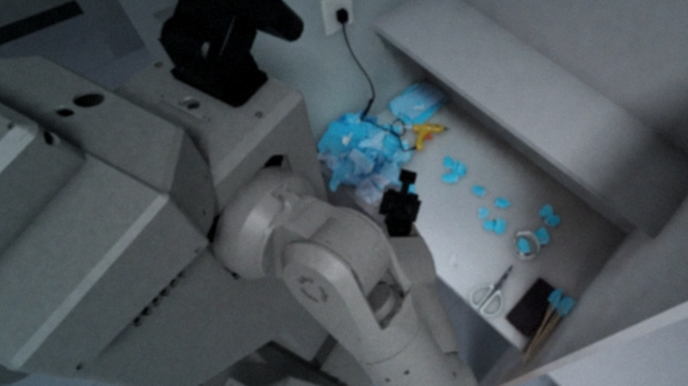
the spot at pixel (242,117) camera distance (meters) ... 0.517
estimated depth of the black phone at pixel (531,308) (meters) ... 0.983
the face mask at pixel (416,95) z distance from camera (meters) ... 1.435
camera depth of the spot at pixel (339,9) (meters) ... 1.016
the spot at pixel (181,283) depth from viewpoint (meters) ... 0.500
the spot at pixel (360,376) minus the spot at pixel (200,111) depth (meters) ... 0.874
